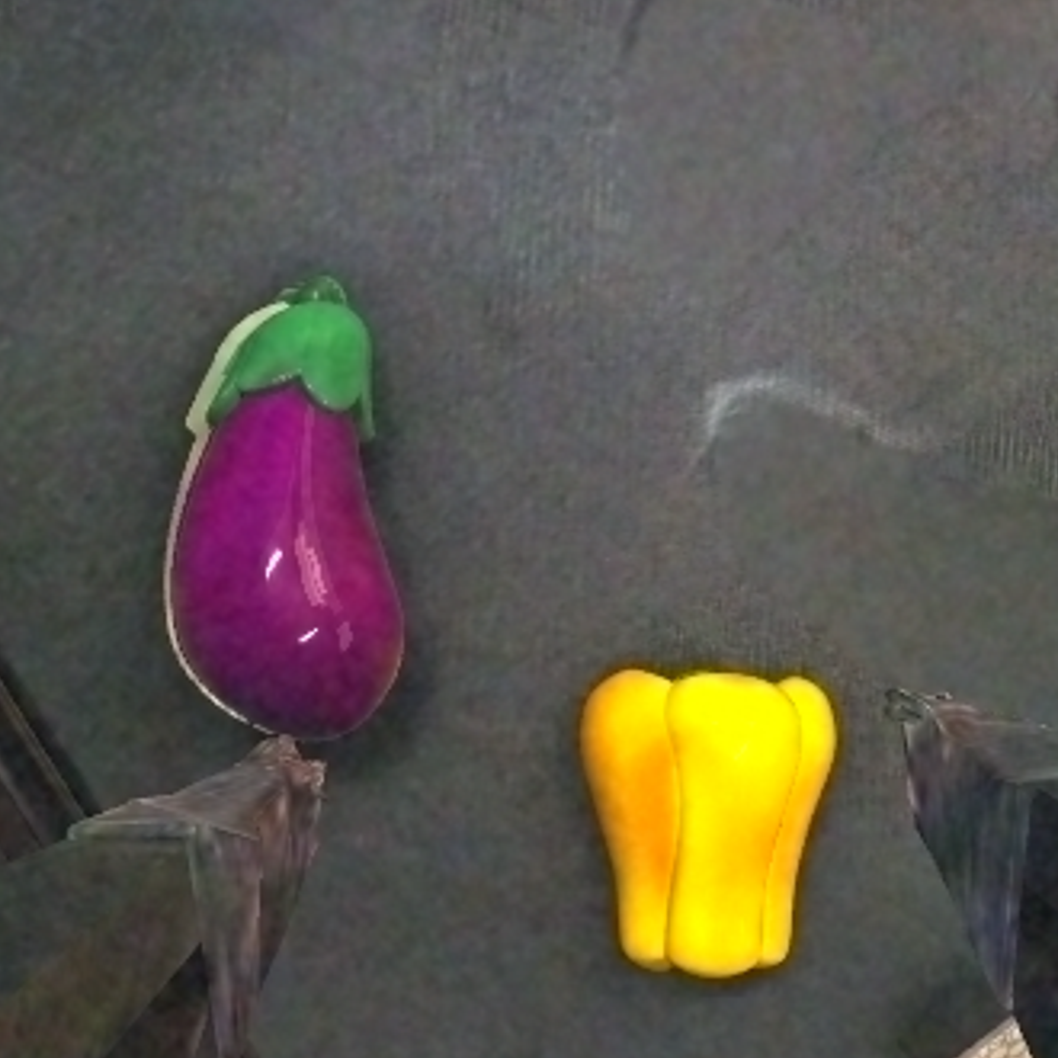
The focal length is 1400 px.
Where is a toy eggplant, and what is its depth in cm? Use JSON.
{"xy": [302, 565], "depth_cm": 23.4}
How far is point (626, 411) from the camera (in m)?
0.279
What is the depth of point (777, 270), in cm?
28.5
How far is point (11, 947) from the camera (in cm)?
9.0
